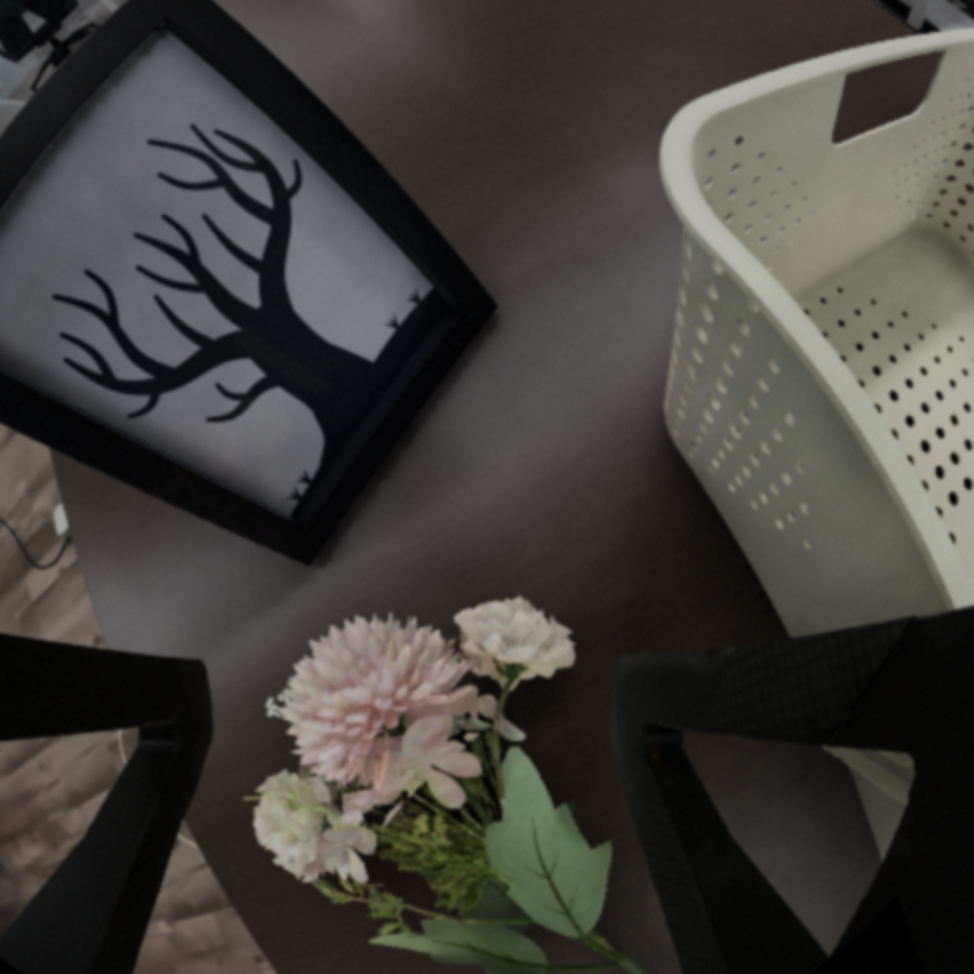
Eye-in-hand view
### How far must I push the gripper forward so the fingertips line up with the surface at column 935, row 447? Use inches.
About 4 inches

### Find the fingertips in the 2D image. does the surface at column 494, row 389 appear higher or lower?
Higher

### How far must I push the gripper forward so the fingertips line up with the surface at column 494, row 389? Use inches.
About 7 inches

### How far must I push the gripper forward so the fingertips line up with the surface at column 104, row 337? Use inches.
About 3 inches

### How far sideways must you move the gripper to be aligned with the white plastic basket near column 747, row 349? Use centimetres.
Right 8 centimetres

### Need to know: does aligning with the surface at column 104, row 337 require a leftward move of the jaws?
Yes

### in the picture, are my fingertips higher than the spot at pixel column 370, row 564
No

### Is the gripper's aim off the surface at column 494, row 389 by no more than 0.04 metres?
No

